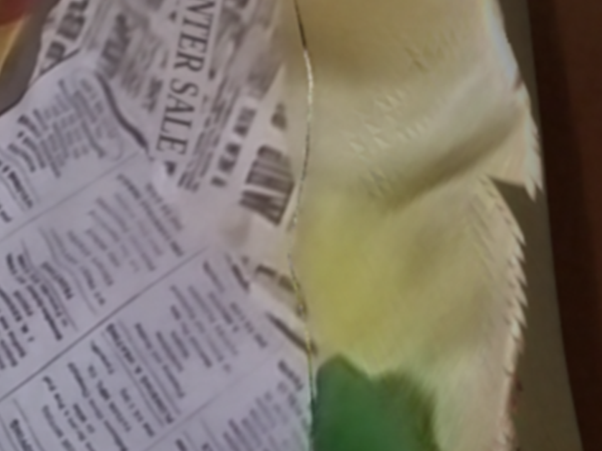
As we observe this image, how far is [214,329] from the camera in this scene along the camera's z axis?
405mm

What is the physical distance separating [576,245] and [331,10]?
1.964 ft

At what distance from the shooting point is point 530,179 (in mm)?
561

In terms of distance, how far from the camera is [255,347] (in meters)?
0.41

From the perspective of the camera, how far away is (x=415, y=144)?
486mm

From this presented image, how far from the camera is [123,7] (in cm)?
45.7

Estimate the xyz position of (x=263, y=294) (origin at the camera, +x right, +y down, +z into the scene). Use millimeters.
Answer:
(-14, 26, 414)

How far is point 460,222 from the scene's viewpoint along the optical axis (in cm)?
48.7

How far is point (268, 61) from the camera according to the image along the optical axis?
0.46 m

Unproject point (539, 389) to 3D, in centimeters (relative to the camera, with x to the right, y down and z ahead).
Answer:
(10.3, 7.1, 46.9)

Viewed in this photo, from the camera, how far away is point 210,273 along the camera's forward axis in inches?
16.29

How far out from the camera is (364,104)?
471 millimetres

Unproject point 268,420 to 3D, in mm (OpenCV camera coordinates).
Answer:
(-12, 71, 395)
